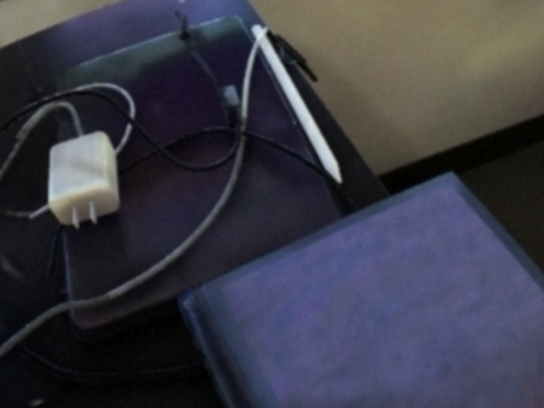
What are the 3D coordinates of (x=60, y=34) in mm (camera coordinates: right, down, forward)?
(-230, -181, 528)

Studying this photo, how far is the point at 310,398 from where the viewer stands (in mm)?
222

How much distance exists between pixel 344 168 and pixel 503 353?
0.593ft

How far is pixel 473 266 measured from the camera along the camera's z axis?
0.835 feet

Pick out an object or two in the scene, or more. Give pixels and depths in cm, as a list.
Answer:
- long white cable [40, 320]: 28.0 cm
- white pen [331, 161]: 36.0 cm
- white power adapter [79, 167]: 33.1 cm

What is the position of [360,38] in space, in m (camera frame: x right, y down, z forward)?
(0.145, -0.278, 0.859)

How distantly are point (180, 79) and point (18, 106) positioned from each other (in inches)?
6.59

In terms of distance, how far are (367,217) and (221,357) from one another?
106 mm

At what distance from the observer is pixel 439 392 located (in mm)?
215

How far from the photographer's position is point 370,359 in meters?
0.230

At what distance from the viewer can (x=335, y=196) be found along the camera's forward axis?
35.3 centimetres

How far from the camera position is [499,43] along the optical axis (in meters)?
0.979

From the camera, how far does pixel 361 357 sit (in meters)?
0.231

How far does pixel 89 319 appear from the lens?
0.988 ft
